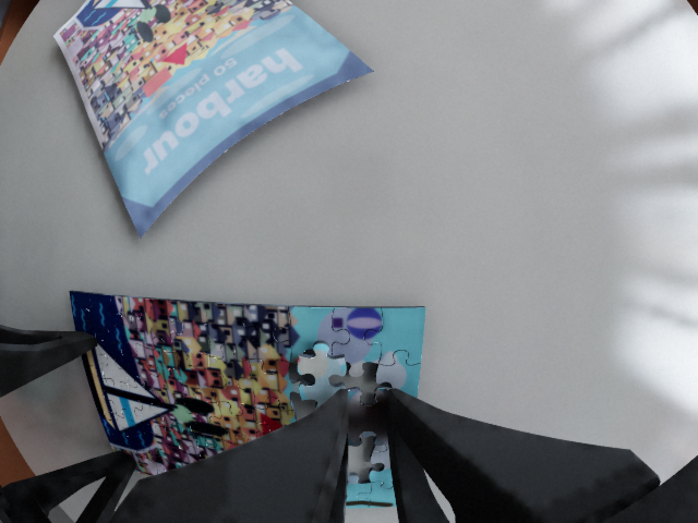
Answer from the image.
Query: How much distance lies between pixel (x=671, y=345) and the colourful puzzle packet @ (x=245, y=67), point to point? In inches, please. No need to be exact. Return JSON.
Result: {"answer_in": 10}
Query: How far away does pixel (x=671, y=345) sit from the point where this was shot? In inches, please. No need to be exact. Return JSON.
Result: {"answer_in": 4}
Query: Find the distance between pixel (x=351, y=169) and pixel (x=399, y=345). In inches, please. No need to be exact. Return JSON.
Result: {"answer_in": 2}
Query: Find the depth of pixel (x=424, y=376). In inches, please. No need to be exact. Return JSON.
Result: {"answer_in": 4}
Query: Between pixel (x=280, y=57) and pixel (x=500, y=184), how far is it? In inches, please. No need to be exact. Return JSON.
Result: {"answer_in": 3}
Query: What is the distance between the camera and the colourful puzzle packet @ (x=245, y=67)? In inches, please. No need to be exact. Return JSON.
Result: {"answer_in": 3}
Query: Any idea how far pixel (x=260, y=29) is from pixel (x=424, y=376)? In inches, please. No need to be exact. Return JSON.
Result: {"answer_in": 5}
Query: What's the camera's distance to pixel (x=280, y=57)? In inches, please. No need to be exact. Return JSON.
Result: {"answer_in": 3}
